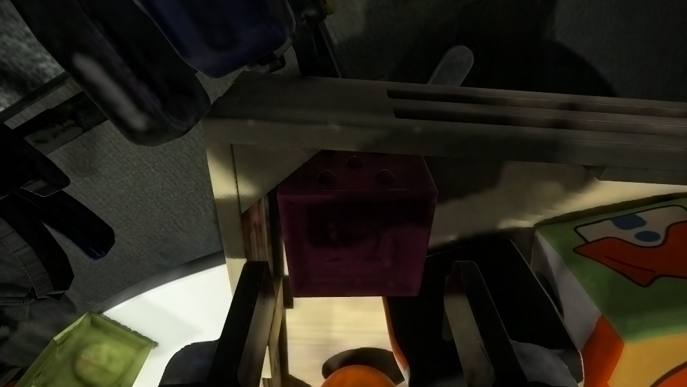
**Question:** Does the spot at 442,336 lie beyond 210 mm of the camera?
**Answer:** No

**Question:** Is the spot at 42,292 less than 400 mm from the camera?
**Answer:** Yes

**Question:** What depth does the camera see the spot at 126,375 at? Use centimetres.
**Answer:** 23.8

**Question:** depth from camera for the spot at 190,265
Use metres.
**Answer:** 0.226

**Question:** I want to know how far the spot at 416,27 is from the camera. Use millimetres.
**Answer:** 801

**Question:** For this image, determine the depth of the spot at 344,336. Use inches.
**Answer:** 9.8

